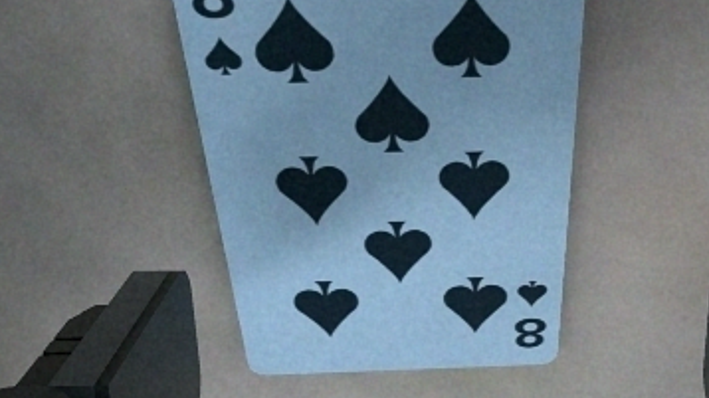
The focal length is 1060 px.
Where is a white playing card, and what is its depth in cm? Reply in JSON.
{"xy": [458, 46], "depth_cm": 15.3}
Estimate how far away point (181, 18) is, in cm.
14.7
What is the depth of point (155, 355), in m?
0.13
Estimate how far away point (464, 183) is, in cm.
16.9
